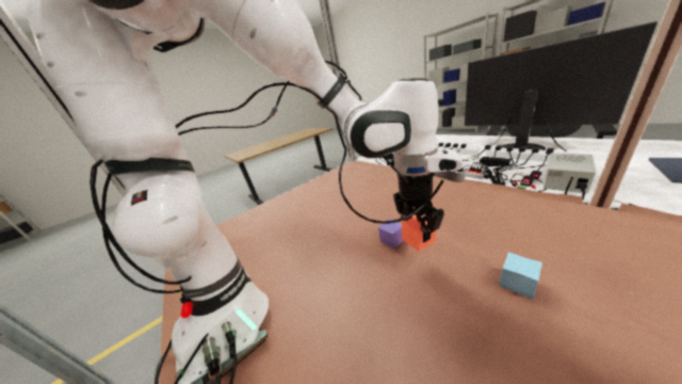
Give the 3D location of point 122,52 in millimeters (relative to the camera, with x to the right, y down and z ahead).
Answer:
(-295, -187, 277)

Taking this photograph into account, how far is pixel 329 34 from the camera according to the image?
1.17 m

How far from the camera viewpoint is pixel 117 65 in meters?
0.27

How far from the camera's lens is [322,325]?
492 millimetres

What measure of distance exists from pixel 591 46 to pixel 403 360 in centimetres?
134.2

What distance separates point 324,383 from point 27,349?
90.5cm

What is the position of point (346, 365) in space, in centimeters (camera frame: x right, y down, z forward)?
(1.2, 34.7, 41.2)

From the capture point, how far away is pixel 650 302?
0.40 meters

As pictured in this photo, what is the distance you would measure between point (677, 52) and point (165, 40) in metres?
1.01

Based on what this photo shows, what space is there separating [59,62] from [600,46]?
5.040 ft

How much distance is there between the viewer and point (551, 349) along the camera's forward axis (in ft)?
1.22

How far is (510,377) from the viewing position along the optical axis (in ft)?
1.15

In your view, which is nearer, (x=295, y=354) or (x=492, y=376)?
(x=492, y=376)

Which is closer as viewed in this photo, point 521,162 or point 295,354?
point 295,354

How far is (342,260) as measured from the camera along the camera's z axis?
66.4 centimetres

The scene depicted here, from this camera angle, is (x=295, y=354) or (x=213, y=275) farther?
(x=295, y=354)

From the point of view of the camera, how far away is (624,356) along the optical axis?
344 millimetres
